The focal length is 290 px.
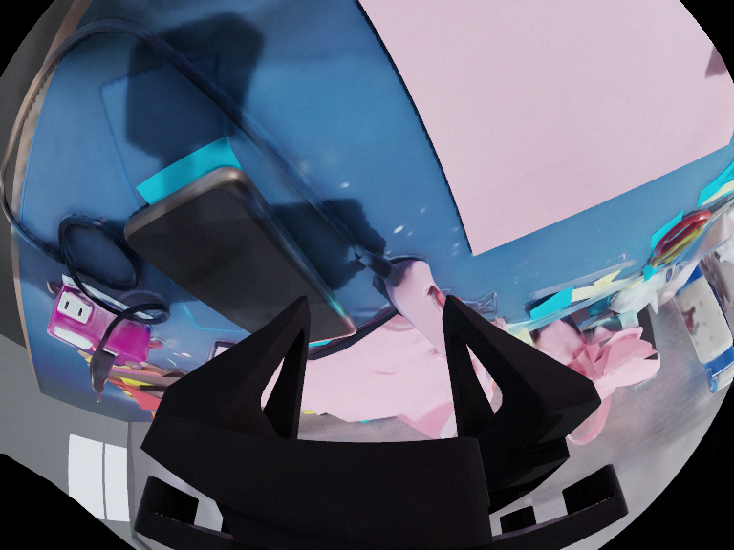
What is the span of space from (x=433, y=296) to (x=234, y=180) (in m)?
0.120

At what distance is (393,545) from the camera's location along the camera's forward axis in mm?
31

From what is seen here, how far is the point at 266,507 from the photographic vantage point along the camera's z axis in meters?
0.037

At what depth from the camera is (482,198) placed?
13.4cm

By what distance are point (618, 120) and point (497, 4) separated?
94 mm

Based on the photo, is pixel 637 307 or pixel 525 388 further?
pixel 637 307

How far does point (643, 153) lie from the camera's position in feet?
0.353

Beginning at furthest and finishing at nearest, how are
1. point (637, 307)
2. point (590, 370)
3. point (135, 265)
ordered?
point (637, 307)
point (590, 370)
point (135, 265)

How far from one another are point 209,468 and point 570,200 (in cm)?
20.1

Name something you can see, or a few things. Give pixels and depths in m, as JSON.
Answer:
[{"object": "pink paper craft", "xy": [613, 360], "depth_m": 0.253}, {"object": "black smartphone", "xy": [251, 264], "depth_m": 0.139}, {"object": "black cable", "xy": [210, 88], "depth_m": 0.071}]

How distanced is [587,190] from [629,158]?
0.038 meters

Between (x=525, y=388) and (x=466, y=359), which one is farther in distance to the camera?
(x=466, y=359)

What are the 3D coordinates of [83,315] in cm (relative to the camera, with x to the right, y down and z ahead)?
(-20.8, 3.0, 13.6)

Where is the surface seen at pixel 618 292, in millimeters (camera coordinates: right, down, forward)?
(351, 25, 291)

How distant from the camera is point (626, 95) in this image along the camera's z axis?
3.14 inches

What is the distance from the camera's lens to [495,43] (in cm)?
7.1

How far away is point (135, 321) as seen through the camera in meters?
0.180

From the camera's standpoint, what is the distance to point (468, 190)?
0.130 meters
